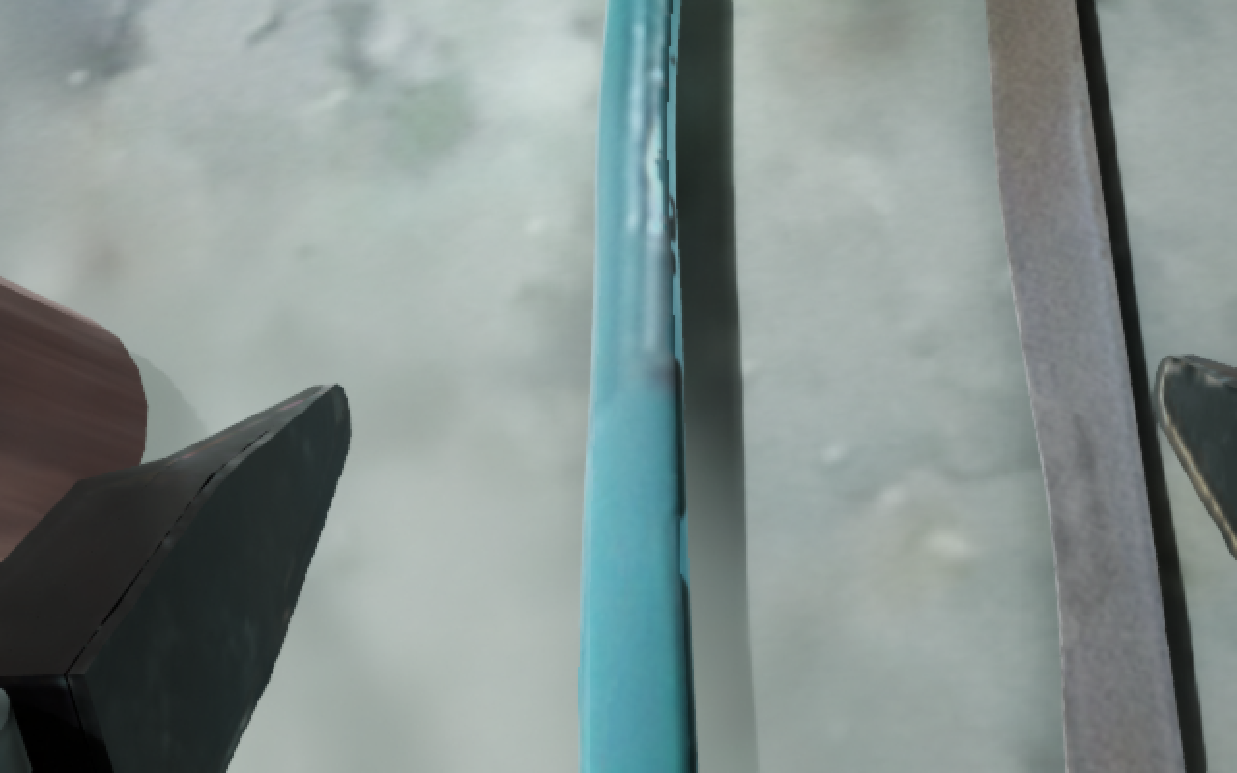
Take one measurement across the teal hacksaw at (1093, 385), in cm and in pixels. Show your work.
Real size ~ 2.0 cm
Edges: (1028, 393), (1130, 381)
Size in pixels = sqrt((1130 - 1028)**2 + (393 - 381)**2) = 103 px
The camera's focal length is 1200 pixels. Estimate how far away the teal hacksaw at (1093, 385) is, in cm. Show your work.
Depth = focal length * real size / size in pixels = 1200 * 2.0 / 103 = 23.3 cm
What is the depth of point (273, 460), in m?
0.109
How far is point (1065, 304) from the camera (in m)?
0.250
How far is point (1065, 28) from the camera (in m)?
0.269
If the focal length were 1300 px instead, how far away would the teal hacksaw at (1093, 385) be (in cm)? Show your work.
Depth = focal length * real size / size in pixels = 1300 * 2.0 / 103 = 25.2 cm
